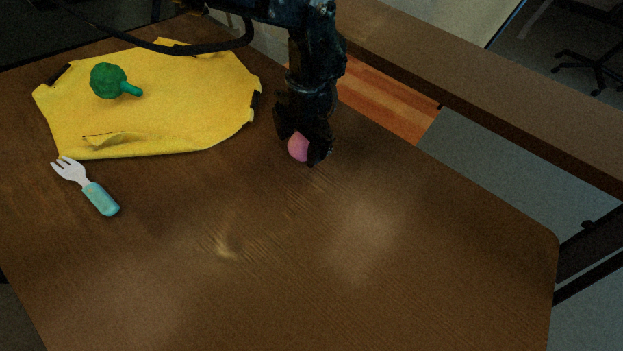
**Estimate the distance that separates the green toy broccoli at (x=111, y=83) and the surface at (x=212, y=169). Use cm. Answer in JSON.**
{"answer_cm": 19.8}

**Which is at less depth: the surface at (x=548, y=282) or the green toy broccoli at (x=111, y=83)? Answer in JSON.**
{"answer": "surface at (x=548, y=282)"}

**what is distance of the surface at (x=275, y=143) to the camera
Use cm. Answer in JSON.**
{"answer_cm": 31.4}

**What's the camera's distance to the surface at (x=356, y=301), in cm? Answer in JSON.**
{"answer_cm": 21.4}

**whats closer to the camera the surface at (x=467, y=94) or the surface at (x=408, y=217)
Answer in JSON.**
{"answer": "surface at (x=467, y=94)"}

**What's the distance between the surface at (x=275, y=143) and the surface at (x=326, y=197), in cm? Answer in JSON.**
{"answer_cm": 11.5}

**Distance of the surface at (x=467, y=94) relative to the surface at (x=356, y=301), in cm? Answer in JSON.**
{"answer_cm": 24.0}

